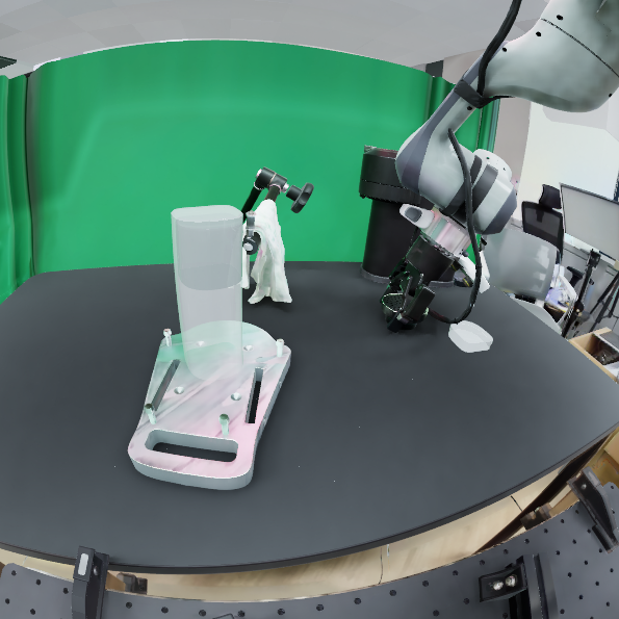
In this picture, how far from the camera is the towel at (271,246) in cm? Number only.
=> 51.3
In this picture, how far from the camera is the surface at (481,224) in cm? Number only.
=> 38.0
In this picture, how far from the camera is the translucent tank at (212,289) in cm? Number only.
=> 32.3
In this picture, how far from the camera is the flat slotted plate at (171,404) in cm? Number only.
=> 33.3
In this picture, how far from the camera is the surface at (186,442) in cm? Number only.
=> 30.6
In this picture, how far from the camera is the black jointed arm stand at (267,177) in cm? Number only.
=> 60.4
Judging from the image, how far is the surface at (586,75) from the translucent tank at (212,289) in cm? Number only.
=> 44.1
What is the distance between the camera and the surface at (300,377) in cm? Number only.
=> 43.6
